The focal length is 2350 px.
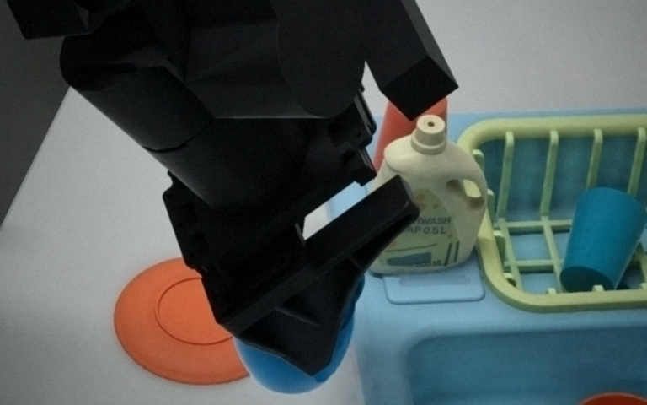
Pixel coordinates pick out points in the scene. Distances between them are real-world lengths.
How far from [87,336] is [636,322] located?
30.7cm

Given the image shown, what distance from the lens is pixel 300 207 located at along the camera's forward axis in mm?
1008

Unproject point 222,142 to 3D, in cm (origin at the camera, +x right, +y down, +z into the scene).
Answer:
(-4.2, -2.5, 98.3)

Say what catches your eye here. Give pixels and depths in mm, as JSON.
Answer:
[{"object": "yellow plate rack", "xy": [496, 233], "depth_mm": 1237}]

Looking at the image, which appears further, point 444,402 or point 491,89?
point 491,89

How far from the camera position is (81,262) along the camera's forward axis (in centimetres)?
134.3

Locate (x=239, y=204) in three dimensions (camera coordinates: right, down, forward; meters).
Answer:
(-0.036, 0.001, 1.012)

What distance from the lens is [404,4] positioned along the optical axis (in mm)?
986

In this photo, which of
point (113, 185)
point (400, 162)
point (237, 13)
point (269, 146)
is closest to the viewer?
point (237, 13)

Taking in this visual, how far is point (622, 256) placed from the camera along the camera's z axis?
127.8 cm

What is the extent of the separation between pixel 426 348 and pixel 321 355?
0.127 meters

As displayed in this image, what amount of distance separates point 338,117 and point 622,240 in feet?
1.011

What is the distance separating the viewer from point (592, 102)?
1.473 metres

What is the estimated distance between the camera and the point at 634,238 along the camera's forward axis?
1288 millimetres

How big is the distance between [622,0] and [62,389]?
0.494 meters

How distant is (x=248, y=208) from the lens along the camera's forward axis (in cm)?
101.5

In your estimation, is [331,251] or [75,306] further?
[75,306]

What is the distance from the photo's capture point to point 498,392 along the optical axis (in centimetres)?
122.7
